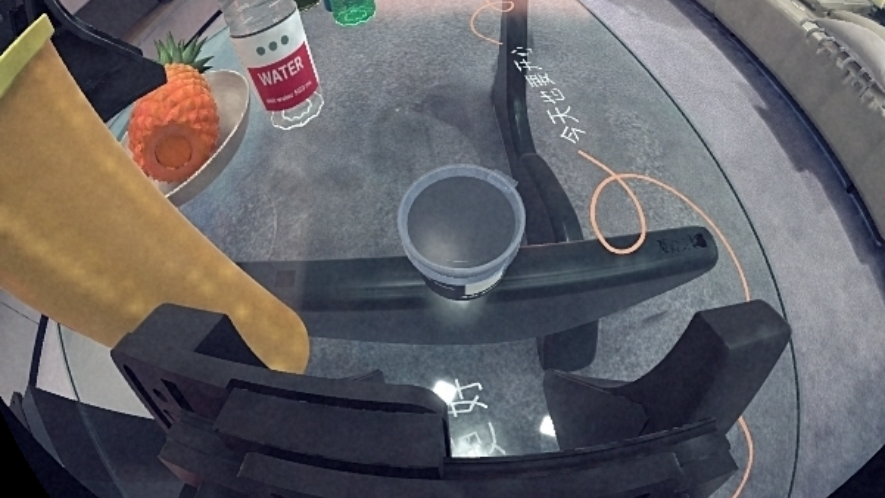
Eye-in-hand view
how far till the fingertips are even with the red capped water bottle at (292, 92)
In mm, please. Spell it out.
one hundred eighty-four millimetres

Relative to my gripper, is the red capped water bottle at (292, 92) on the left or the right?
left

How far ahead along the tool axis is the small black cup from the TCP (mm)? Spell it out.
seventy millimetres

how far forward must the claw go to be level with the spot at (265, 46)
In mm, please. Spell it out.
one hundred fifty-two millimetres

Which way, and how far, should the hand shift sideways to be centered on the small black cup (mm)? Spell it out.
right three millimetres

